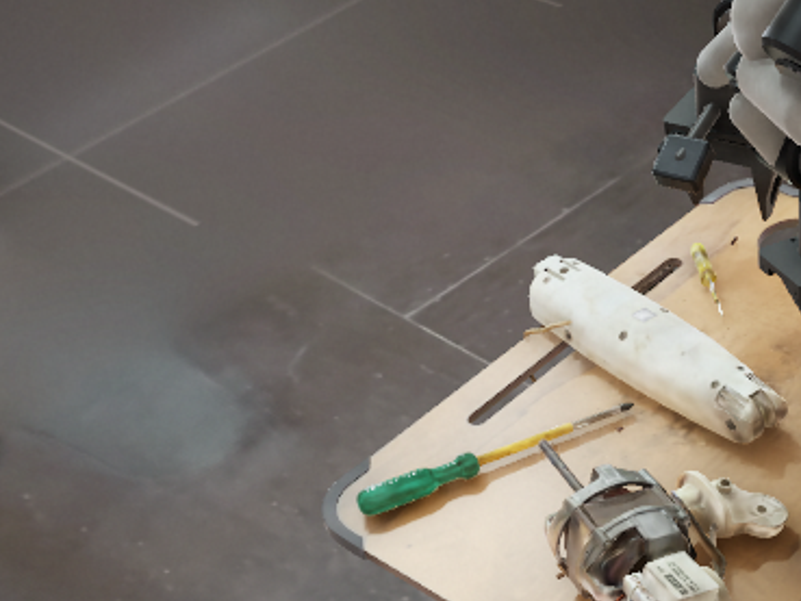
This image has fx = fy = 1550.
[INFO] the white plastic housing at [719, 400] - width (feet): 0.2
[INFO] farther object (the grey motor at [652, 569] | the white plastic housing at [719, 400]): white plastic housing
[INFO] the green handled screwdriver at [387, 500] depth value (feet): 4.0
